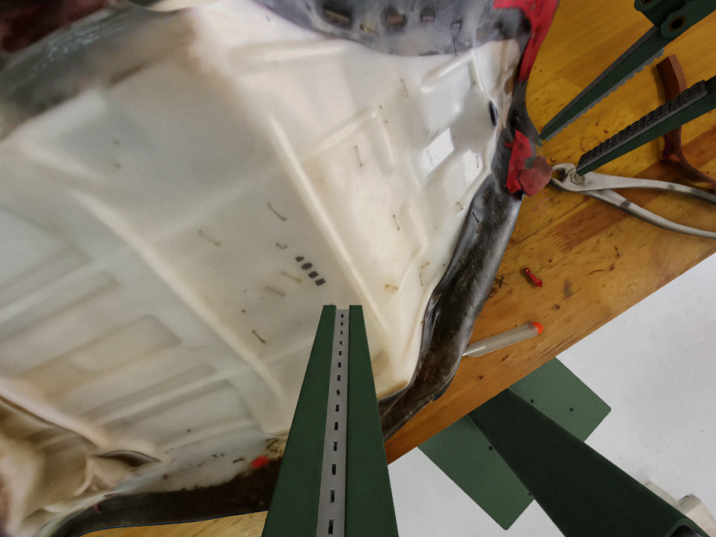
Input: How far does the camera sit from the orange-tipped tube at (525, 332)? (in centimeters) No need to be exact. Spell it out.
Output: twenty-six centimetres
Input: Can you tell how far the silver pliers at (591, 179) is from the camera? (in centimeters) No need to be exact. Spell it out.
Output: twenty-seven centimetres
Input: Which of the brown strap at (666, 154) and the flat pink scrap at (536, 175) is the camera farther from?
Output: the brown strap
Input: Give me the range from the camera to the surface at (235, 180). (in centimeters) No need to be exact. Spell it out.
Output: nine centimetres
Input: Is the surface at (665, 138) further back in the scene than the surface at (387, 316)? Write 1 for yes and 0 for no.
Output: 1
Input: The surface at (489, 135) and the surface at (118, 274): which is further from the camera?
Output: the surface at (489, 135)
